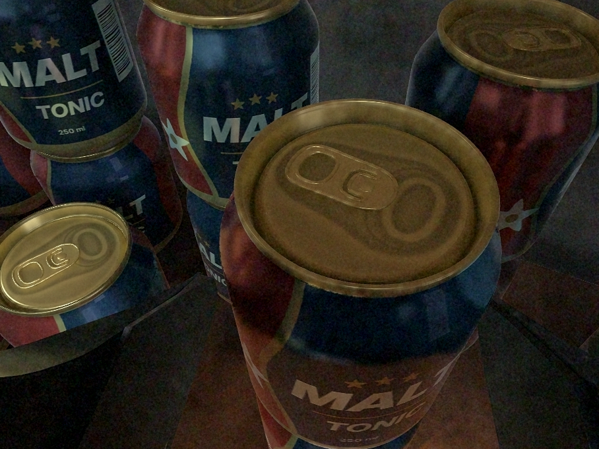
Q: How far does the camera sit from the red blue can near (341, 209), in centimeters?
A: around 9.3 cm
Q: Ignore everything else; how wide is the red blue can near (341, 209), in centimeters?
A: around 5.6 cm
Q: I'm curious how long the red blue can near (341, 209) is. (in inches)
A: around 3.6 in
